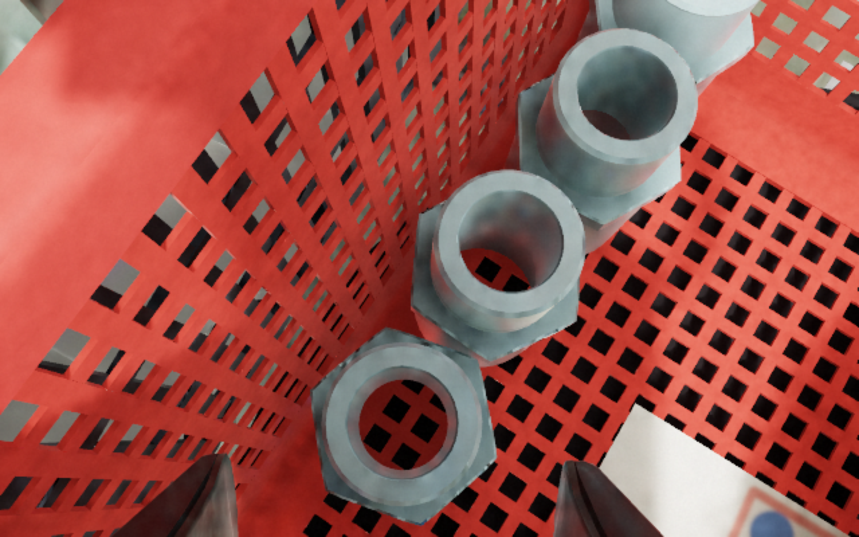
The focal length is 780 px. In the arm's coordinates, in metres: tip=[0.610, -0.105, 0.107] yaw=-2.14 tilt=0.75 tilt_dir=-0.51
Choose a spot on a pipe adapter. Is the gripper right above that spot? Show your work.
Pipe adapter: at (466, 424)
Going straight down, the gripper lands at: (400, 495)
Error right in the picture ≈ 0.010 m
Error up in the picture ≈ 0.011 m
Picture right, in the arm's axes = (cos(yaw), sin(yaw)) = (cos(-2.14), sin(-2.14)) = (-0.539, -0.842)
Picture up, in the arm's axes = (-sin(yaw), cos(yaw)) = (0.842, -0.539)
Move = error right × picture right + error up × picture up = 0.010 × (-0.539, -0.842) + 0.011 × (0.842, -0.539) = (0.004, -0.014) m
Goal = tip + move = (0.610, -0.105) + (0.004, -0.014) = (0.614, -0.119) m
Length of the move = √(0.004² + (-0.014)²) = 0.015 m
Lined up (within 0.02 m)? 0.015 < 0.02, so yes
